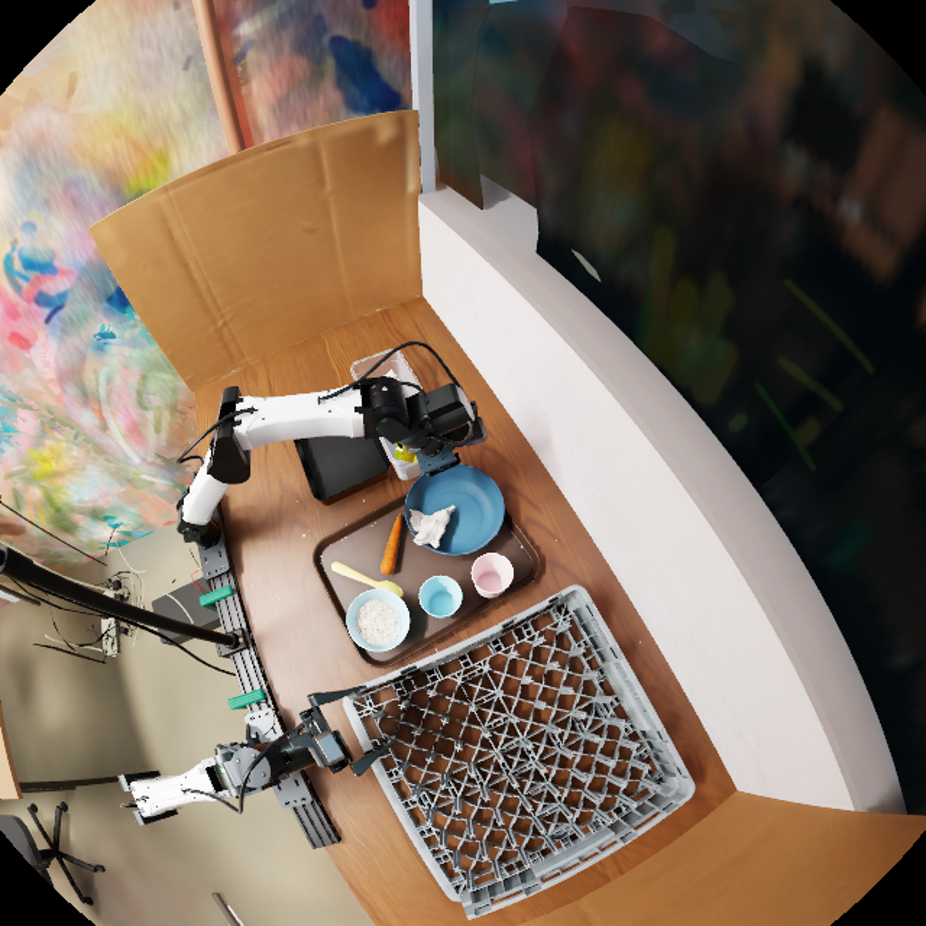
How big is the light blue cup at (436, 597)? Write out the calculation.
Physical span ≈ 7.8 cm
Edge pixels: (419, 597), (461, 597)
Span in the image = 461 − 419 = 42 px
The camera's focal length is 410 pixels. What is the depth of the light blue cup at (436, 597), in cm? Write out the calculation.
Distance from the camera = focal length × physical span / span in the image = 410 × 7.8 / 42 = 76.1 cm
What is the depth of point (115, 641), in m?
1.264
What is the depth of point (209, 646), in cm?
134.6
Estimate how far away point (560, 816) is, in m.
0.546
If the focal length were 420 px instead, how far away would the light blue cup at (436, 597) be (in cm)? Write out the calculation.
Distance from the camera = focal length × physical span / span in the image = 420 × 7.8 / 42 = 78.0 cm
